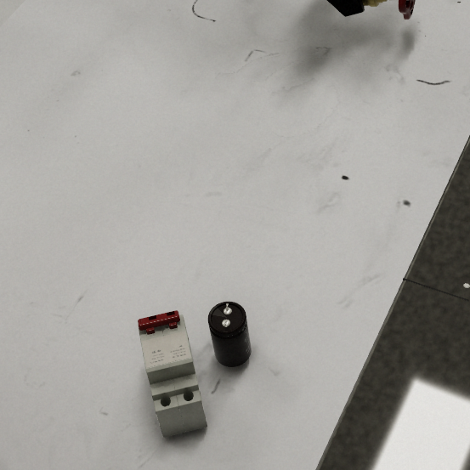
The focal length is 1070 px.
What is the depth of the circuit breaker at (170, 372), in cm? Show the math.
Actual size ≈ 8.9 cm
Edge pixels: (157, 314), (185, 431)
Apparent size = √((185 − 157)² + (431 − 314)²) = 120 px
Distance = focal length × actual size / apparent size = 1070 × 8.9 / 120 = 79.4 cm
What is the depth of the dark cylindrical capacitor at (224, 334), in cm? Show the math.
Actual size ≈ 2.9 cm
Edge pixels: (211, 337), (249, 331)
Apparent size = √((249 − 211)² + (337 − 331)²) = 38 px
Distance = focal length × actual size / apparent size = 1070 × 2.9 / 38 = 81.7 cm
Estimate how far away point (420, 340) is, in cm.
71.3
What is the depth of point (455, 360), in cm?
70.1
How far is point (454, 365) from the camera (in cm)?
69.9
